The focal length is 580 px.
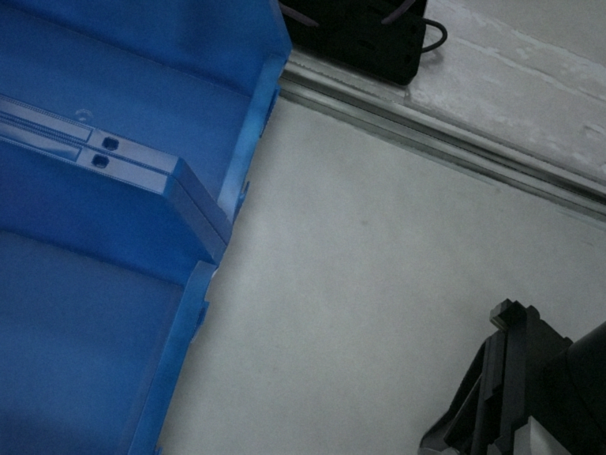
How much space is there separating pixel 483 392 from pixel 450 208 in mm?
230

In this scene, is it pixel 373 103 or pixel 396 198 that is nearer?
pixel 396 198

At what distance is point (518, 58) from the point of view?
52.0 cm

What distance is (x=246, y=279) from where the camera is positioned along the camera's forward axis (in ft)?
1.235

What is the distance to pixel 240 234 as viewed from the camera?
1.270ft

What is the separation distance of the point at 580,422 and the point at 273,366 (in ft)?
0.663

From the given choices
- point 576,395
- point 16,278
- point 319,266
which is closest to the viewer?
point 576,395

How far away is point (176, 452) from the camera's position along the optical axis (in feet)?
1.069

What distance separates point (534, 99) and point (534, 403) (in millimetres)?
375

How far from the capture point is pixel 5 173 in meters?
0.276

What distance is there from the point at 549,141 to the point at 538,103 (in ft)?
0.126

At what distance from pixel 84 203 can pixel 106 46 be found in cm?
17.4

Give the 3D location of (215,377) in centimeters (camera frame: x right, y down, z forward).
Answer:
(-5.2, 8.9, 34.7)

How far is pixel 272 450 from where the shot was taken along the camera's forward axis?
34.0cm

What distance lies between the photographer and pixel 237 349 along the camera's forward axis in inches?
14.07

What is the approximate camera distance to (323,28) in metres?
0.437

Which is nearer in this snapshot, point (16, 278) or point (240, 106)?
point (16, 278)

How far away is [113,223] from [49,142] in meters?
0.058

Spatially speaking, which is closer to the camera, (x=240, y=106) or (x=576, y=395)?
(x=576, y=395)

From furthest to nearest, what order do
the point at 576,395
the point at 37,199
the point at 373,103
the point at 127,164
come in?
the point at 373,103, the point at 37,199, the point at 127,164, the point at 576,395

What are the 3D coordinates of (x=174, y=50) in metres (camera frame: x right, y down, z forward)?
(-0.088, -0.122, 0.403)

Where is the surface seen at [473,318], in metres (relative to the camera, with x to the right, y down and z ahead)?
(0.120, 0.064, 0.412)

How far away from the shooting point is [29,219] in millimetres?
321
